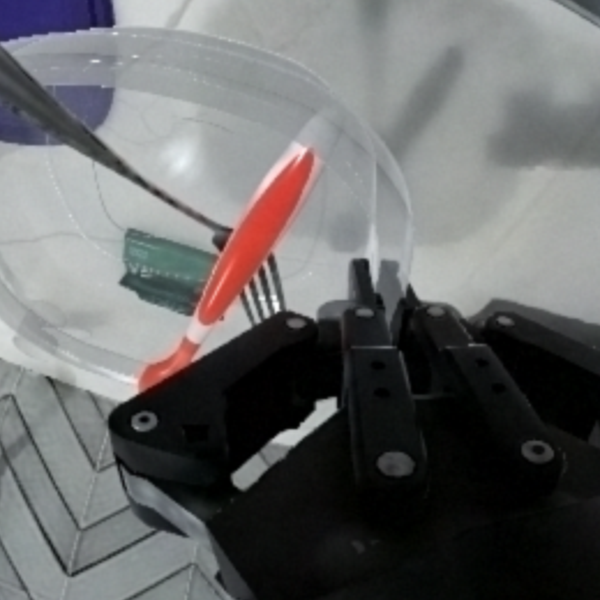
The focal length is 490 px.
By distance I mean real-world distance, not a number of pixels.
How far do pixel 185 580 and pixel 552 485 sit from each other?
2.003 ft

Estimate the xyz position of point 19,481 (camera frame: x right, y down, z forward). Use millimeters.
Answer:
(-364, 247, 550)

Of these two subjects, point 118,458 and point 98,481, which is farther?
point 98,481

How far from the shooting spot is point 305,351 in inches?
4.62

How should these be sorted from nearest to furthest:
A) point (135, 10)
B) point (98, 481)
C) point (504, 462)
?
point (504, 462)
point (135, 10)
point (98, 481)

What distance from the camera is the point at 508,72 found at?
0.220m

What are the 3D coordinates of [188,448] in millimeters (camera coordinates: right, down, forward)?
(-19, 26, 82)

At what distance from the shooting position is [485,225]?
1.014ft

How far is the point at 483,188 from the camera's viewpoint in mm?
285

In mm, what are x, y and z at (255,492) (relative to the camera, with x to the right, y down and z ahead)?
(-8, 33, 79)

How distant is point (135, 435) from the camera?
0.084 meters

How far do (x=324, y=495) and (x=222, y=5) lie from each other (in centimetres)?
22.6

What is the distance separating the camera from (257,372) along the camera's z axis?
0.107 metres

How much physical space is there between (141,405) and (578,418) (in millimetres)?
107

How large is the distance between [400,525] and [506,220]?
0.276 metres

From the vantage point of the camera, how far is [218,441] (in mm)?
84

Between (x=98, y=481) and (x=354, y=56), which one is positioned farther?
(x=98, y=481)

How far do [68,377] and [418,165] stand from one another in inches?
21.76

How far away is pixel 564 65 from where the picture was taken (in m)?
0.209

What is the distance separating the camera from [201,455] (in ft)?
0.268

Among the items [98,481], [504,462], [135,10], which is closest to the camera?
[504,462]

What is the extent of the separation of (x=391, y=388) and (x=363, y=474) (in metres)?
0.022
